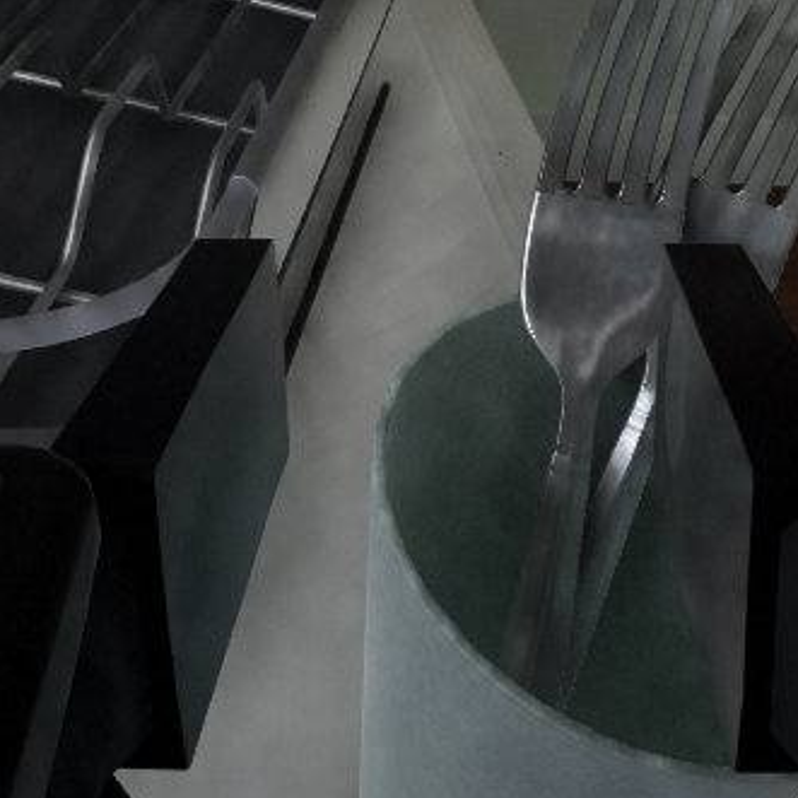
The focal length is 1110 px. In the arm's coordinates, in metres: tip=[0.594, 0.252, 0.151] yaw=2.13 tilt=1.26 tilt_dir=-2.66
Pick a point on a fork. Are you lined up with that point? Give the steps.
Fork: pixel (714, 203)
Going straight down, the gripper lands: below the picture
Offset right in the picture ≈ 0.049 m
Offset up in the picture ≈ 0.084 m
Picture right, in the arm's axes = (cos(yaw), sin(yaw)) = (cos(2.13), sin(2.13)) = (-0.531, 0.848)
Picture up, in the arm's axes = (-sin(yaw), cos(yaw)) = (-0.848, -0.531)
Move = offset right × picture right + offset up × picture up = 0.049 × (-0.531, 0.848) + 0.084 × (-0.848, -0.531) = (-0.097, -0.003) m
Goal = tip + move = (0.594, 0.252) + (-0.097, -0.003) = (0.497, 0.249) m
Distance to move = √((-0.097)² + (-0.003)²) = 0.097 m
Lined up (within 0.02 m)? 0.097 ≥ 0.02, so no
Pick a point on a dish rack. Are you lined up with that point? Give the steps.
Dish rack: pixel (319, 87)
Going straight down, the gripper lands: below the picture
Offset right in the picture ≈ -0.025 m
Offset up in the picture ≈ 0.156 m
Picture right, in the arm's axes = (cos(yaw), sin(yaw)) = (cos(2.13), sin(2.13)) = (-0.531, 0.848)
Picture up, in the arm's axes = (-sin(yaw), cos(yaw)) = (-0.848, -0.531)
Move = offset right × picture right + offset up × picture up = -0.025 × (-0.531, 0.848) + 0.156 × (-0.848, -0.531) = (-0.119, -0.104) m
Goal = tip + move = (0.594, 0.252) + (-0.119, -0.104) = (0.475, 0.148) m
Distance to move = √((-0.119)² + (-0.104)²) = 0.158 m
Lined up (within 0.02 m)? 0.158 ≥ 0.02, so no
